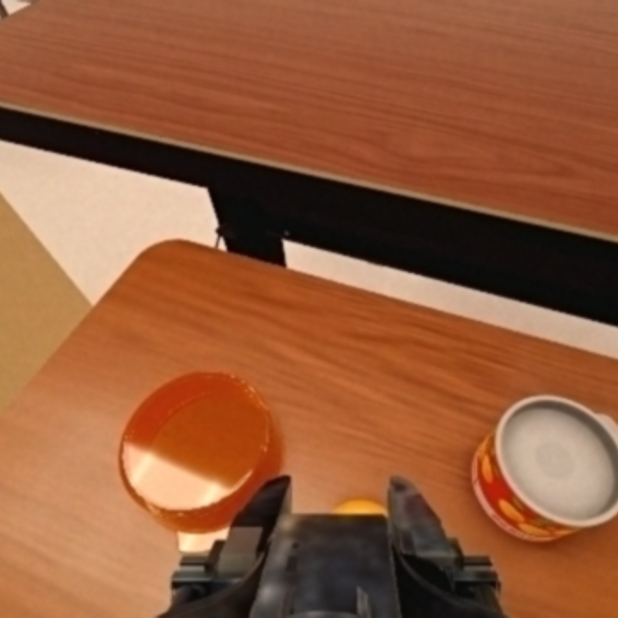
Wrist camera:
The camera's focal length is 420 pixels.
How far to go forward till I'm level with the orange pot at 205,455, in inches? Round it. ~2 inches.
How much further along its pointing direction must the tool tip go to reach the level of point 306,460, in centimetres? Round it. ~9 centimetres.
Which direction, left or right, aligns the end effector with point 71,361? Left.
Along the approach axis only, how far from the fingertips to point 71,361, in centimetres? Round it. ~13 centimetres.
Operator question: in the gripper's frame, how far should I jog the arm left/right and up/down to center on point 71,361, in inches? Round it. Left by 8 inches / up by 1 inch.
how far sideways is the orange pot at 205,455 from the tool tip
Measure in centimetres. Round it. Left by 7 centimetres.
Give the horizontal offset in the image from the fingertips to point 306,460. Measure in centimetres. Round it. Left by 2 centimetres.
